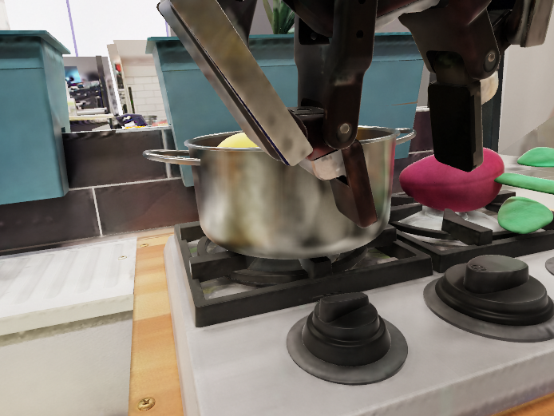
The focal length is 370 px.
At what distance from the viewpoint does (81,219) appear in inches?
12.82

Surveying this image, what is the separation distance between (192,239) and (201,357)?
119 millimetres

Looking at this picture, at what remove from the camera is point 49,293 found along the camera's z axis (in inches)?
9.68

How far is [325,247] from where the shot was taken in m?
0.19

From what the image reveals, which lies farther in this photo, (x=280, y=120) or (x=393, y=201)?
(x=393, y=201)

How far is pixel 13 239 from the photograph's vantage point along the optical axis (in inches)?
12.25

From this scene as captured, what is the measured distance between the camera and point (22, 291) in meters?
0.25

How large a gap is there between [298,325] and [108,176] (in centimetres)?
23.6

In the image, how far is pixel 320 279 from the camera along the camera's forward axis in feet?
0.64

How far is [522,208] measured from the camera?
9.81 inches

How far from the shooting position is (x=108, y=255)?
0.993 feet

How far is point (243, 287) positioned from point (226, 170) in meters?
0.07

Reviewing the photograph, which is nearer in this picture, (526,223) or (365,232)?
(365,232)

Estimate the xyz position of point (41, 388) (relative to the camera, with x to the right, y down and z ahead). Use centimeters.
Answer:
(-15.5, 11.8, 23.9)

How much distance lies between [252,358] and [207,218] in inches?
3.25

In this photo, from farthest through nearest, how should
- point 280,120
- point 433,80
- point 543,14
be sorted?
point 433,80 → point 543,14 → point 280,120

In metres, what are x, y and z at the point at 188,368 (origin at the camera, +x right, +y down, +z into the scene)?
(-0.037, 0.066, 0.152)
